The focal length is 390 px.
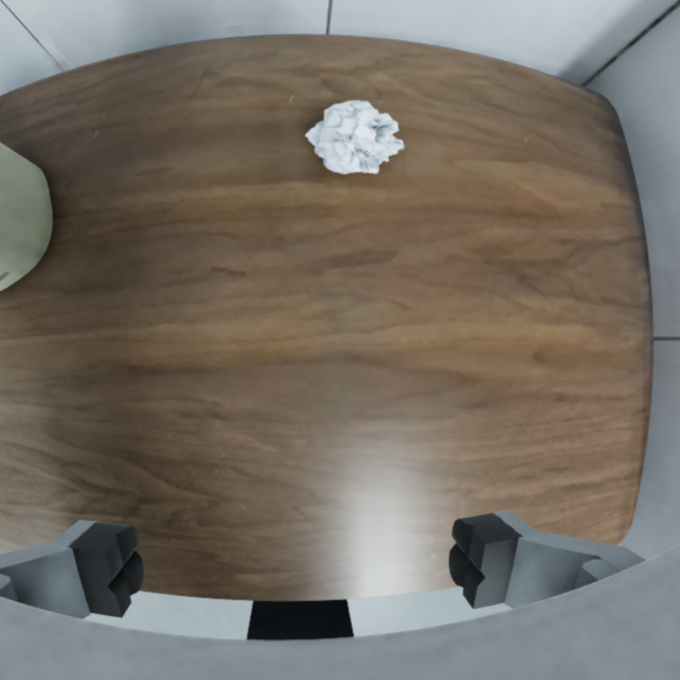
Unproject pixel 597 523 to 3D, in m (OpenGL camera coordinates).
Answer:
(0.315, -0.210, -0.359)

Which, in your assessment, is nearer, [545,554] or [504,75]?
[545,554]

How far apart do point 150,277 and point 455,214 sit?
0.284 m

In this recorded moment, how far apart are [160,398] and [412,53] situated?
1.445 ft

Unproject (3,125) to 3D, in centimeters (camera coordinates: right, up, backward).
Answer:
(-39.6, 27.5, -29.2)

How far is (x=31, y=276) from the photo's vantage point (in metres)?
0.299

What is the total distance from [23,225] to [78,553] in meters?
0.339

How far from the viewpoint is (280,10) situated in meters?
0.354

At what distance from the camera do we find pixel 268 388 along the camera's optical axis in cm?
32.2

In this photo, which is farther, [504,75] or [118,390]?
[504,75]

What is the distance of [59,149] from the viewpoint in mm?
302

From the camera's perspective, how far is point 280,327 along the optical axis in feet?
1.064

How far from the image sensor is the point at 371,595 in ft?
1.080

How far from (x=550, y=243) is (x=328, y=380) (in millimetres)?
266

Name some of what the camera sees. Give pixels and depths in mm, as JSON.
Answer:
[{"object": "crumpled paper", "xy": [348, 124], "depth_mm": 272}]

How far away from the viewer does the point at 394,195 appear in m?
0.337

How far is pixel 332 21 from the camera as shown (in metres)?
0.375

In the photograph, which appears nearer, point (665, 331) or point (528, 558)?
point (528, 558)
